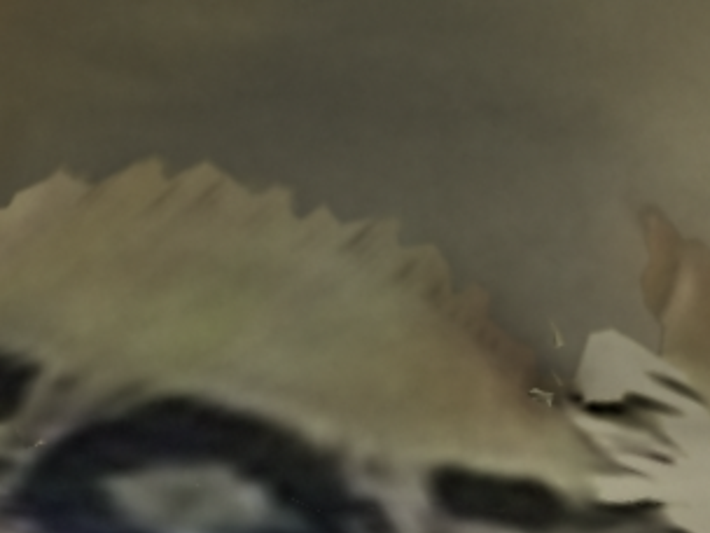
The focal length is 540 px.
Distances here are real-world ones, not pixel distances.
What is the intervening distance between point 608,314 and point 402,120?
4.8 cm

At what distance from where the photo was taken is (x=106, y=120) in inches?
3.83

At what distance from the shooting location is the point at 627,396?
0.256 ft

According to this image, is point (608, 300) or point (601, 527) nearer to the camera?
point (601, 527)

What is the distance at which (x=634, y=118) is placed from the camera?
0.087 meters

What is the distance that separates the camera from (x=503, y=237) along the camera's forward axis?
3.48 inches

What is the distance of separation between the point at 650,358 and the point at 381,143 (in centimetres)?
5.9

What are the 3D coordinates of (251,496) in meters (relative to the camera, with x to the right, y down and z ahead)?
(-0.012, 0.028, 0.061)

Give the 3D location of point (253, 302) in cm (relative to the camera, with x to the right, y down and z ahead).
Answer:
(-1.6, 0.6, 8.4)

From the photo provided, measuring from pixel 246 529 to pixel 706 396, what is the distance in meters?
0.072

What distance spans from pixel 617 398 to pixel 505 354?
0.020m

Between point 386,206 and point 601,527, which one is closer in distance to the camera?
point 601,527

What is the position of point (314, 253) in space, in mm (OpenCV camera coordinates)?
(-7, -2, 88)

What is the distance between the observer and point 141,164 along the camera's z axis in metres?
0.094

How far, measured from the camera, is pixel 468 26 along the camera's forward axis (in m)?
0.088

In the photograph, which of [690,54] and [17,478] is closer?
[17,478]

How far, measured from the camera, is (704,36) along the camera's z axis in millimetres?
82

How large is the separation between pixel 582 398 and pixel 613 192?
3.6cm

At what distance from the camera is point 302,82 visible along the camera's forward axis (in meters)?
0.093

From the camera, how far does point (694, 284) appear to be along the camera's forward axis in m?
0.083

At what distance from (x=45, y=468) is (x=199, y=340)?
0.031 meters
